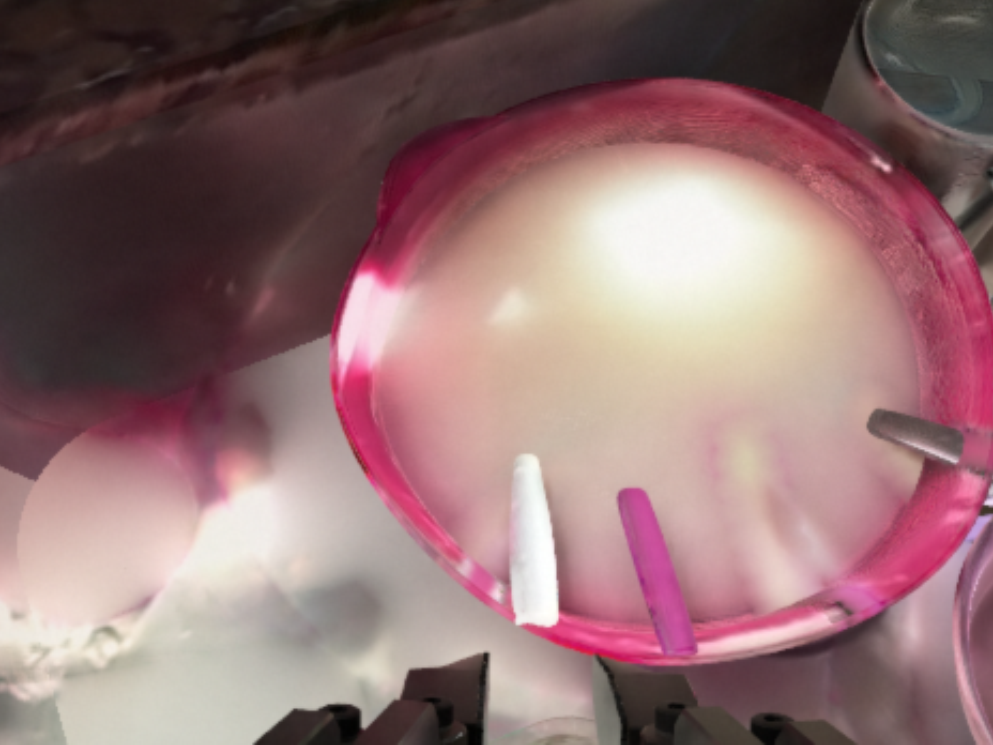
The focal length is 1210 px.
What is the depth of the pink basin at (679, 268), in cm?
36.5
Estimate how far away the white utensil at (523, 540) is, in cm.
34.6
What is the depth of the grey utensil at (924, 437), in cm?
35.4
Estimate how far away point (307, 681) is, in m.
0.383
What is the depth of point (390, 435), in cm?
36.3
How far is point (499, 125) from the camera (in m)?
0.396
